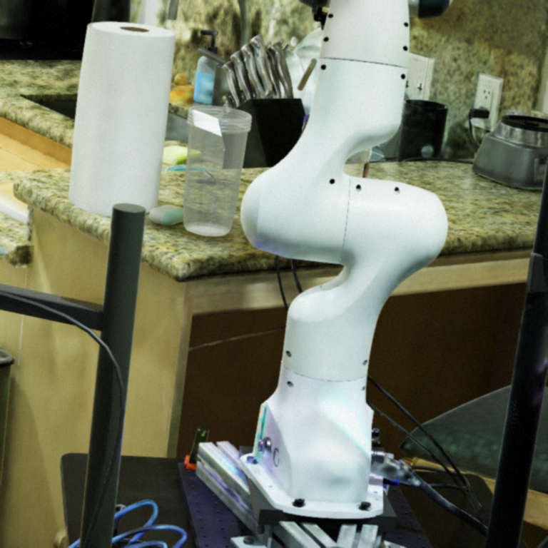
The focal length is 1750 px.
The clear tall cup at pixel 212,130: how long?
Around 0.20 m.
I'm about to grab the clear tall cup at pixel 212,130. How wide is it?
Around 0.09 m.
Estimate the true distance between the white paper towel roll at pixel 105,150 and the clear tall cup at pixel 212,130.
Around 0.20 m.
